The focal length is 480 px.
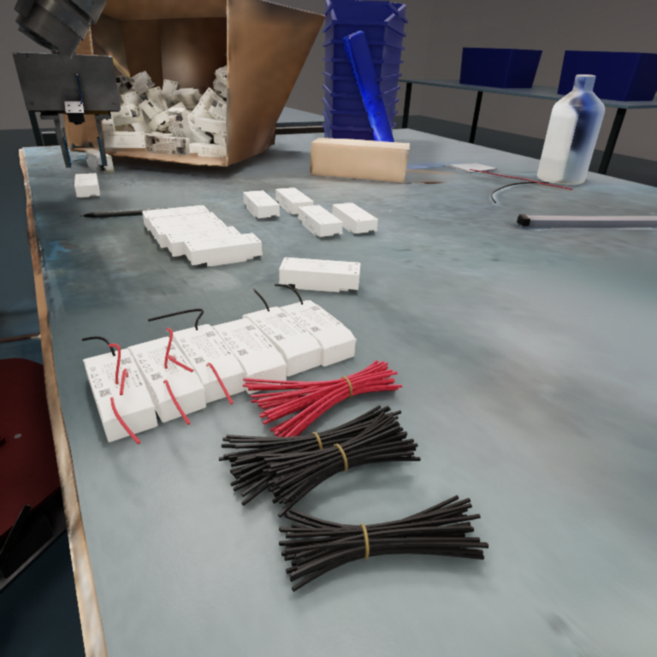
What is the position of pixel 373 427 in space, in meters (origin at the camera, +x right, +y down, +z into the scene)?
(0.031, 0.068, 0.326)

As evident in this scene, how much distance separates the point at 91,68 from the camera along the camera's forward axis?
788mm

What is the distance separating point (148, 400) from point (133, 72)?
121.6cm

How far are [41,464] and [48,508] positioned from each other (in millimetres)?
95

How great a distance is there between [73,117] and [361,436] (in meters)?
0.769

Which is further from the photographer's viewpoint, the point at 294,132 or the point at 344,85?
the point at 294,132

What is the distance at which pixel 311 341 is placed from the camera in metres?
0.426

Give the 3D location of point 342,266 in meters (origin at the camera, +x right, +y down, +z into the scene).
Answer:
(0.017, -0.075, 0.573)

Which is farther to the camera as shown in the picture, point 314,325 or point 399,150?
point 399,150

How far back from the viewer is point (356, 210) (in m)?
0.774

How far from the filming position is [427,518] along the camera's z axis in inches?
11.29

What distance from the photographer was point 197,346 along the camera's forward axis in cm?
41.0

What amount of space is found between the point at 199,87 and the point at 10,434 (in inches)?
39.34

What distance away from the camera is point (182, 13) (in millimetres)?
1088

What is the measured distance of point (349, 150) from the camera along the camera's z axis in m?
1.043

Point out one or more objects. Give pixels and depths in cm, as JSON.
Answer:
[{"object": "white component", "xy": [83, 186], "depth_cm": 84.4}, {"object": "small cardboard box", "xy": [354, 159], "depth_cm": 104.9}, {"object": "blue plastic crate", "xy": [360, 51], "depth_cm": 102.3}, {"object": "wired component", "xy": [123, 405], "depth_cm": 34.3}]

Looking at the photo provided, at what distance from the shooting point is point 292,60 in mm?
1070
